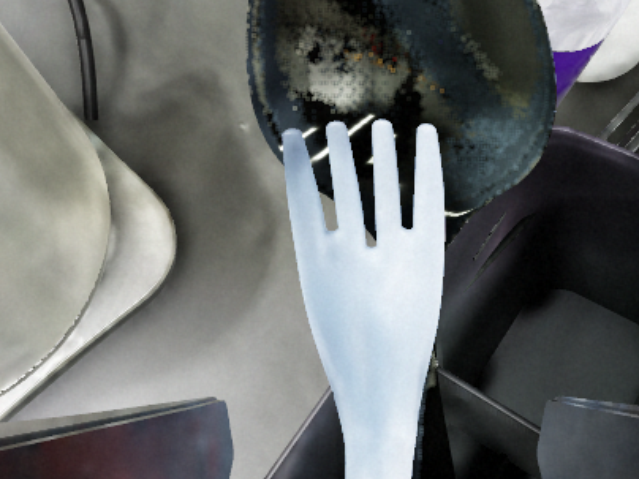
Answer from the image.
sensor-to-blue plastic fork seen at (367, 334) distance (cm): 14.4
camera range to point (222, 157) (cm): 33.3
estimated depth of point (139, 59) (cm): 34.9
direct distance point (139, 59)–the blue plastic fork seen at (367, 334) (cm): 25.0
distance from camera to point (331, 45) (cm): 13.3
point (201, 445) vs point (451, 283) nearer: point (201, 445)
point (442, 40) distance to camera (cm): 12.8
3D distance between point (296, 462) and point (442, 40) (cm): 9.0
